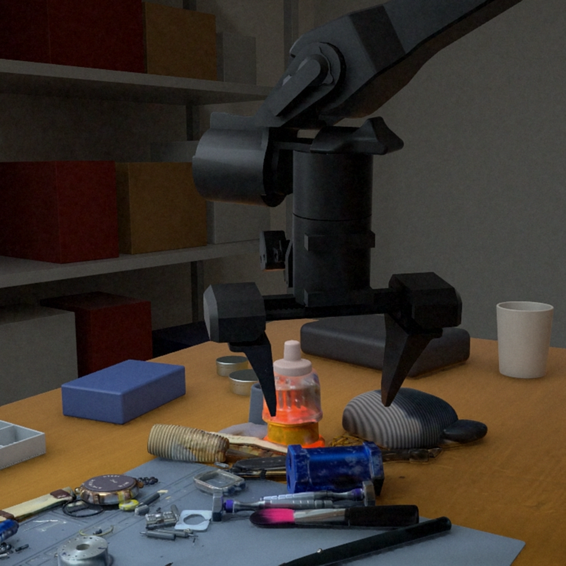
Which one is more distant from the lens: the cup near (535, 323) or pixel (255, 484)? The cup near (535, 323).
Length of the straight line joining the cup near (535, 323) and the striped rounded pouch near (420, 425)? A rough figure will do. 0.30 metres.
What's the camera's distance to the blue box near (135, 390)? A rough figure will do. 0.82 metres.
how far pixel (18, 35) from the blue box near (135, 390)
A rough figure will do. 1.16 metres.
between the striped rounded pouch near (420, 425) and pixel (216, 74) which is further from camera Pixel (216, 74).
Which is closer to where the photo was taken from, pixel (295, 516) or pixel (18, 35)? Pixel (295, 516).
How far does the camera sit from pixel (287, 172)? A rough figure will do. 0.58 metres.
